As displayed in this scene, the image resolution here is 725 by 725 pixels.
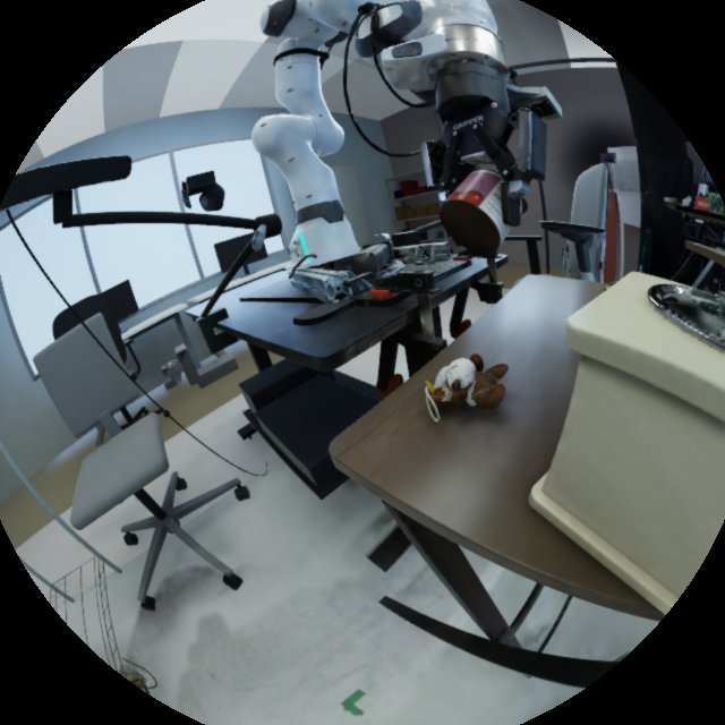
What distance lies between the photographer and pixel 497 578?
0.535 m

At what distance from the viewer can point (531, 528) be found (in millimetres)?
110

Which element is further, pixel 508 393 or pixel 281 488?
pixel 281 488

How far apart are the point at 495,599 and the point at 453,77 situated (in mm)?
1008

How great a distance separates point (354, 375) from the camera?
5.918 ft

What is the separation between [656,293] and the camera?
0.074 m

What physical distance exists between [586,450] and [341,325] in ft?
0.954

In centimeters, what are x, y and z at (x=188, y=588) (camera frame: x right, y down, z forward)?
(-64.9, 84.3, 61.4)

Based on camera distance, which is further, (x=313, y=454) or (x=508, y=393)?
(x=313, y=454)

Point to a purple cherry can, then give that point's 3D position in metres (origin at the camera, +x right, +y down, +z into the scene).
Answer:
(470, 229), at (0.097, -0.119, 0.210)

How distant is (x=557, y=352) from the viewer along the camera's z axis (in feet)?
0.817

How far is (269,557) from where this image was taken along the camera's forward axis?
75.1cm

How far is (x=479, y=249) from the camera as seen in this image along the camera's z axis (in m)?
0.227

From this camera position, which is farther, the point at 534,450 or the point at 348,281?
the point at 348,281

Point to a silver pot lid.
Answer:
(664, 298)

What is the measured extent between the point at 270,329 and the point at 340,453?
264 mm

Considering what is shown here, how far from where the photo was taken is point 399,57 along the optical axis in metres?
0.139

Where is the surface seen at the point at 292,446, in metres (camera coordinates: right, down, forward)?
(-0.228, 0.276, 0.843)

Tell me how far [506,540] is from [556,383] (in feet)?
0.531
